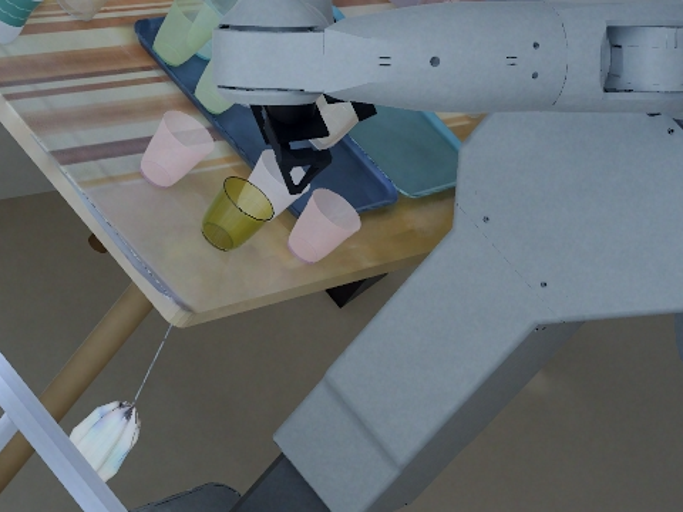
please estimate depth for the pink plastic cup @ (182, 147)
Answer in metres. Roughly is fine. 3.0 m, roughly.
How far back from the lens is the olive yellow cup @ (244, 211) (metres)? Roughly is fine. Roughly 3.0 m.
Quick sanity check: the spot at pixel (450, 420) more than 7 m out from the camera? no
The spot at pixel (678, 168) — depth (metres)? Roughly is fine. About 2.8 m from the camera.
